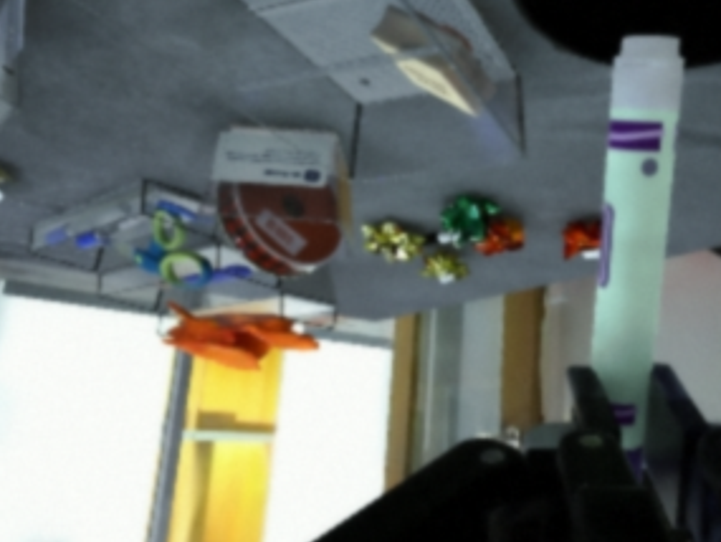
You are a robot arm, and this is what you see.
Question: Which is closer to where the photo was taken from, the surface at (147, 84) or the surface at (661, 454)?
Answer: surface at (661, 454)

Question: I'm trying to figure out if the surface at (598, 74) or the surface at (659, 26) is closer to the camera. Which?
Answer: surface at (659, 26)

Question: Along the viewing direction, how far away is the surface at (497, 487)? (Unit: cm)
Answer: 10.8

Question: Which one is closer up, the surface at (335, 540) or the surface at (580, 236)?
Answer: surface at (335, 540)

